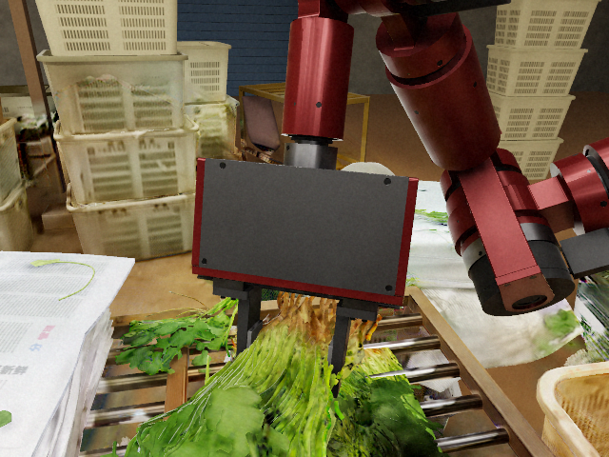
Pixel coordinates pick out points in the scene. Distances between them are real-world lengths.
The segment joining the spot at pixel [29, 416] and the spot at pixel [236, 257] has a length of 24 cm.
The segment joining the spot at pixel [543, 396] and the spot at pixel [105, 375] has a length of 151 cm.
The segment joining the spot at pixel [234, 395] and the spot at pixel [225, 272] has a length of 9 cm.
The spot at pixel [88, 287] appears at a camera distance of 58 cm.
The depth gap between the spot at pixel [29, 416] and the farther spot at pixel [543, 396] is 33 cm.
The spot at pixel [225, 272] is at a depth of 32 cm.
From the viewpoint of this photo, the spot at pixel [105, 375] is 169 cm away.
